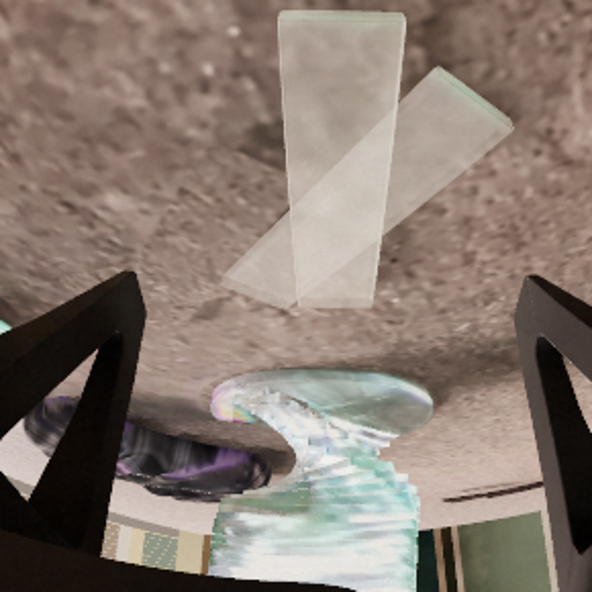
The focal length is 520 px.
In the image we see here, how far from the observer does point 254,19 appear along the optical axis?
0.108 metres

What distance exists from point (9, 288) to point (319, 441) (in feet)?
0.558

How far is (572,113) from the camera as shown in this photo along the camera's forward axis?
0.125m

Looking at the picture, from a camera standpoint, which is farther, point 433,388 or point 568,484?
point 433,388

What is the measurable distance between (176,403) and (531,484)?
1.642 ft

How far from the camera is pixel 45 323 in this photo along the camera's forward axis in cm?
8.5

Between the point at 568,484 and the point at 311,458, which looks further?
the point at 311,458

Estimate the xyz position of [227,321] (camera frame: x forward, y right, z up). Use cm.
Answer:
(23.4, -3.1, -1.2)

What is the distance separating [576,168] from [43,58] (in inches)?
6.42

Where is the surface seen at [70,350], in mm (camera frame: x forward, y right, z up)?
(88, -40, -11)

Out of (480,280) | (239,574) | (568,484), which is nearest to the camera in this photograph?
(568,484)

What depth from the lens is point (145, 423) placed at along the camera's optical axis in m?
0.393

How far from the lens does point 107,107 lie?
5.24 inches

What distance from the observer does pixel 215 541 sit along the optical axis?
284 mm

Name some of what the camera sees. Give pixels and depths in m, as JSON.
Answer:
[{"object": "glass strip", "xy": [329, 201], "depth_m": 0.145}]

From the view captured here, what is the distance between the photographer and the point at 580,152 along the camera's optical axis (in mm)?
137

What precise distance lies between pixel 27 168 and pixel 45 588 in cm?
15.2

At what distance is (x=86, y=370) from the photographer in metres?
0.308
